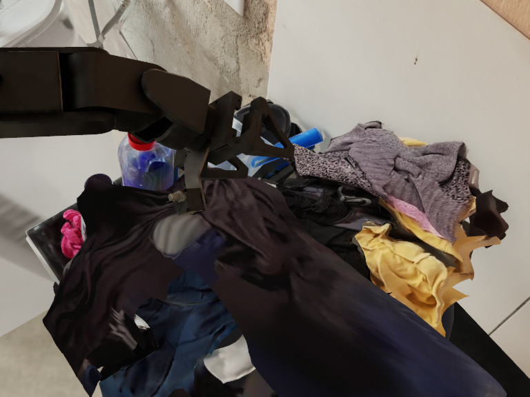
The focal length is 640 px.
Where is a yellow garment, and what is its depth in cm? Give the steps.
Pixel: (409, 264)
Opposite edges: (365, 222), (461, 281)
Size in the image = √((461 - 365)² + (281 - 222)²) = 113 px
True size ≈ 14.6 cm
Distance = focal length × true size / size in the image = 640 × 14.6 / 113 = 82.7 cm
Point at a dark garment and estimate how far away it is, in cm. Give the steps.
Pixel: (268, 238)
Opposite edges: (248, 343), (335, 253)
Size in the image = √((335 - 248)² + (343 - 253)²) = 125 px
True size ≈ 15.3 cm
Distance = focal length × true size / size in the image = 640 × 15.3 / 125 = 78.3 cm
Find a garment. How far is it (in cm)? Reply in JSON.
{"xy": [170, 237], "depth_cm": 82.0}
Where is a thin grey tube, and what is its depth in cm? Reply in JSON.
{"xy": [120, 13], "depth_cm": 140.0}
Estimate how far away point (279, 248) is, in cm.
79.4
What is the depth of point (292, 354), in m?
0.775
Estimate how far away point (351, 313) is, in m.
0.772
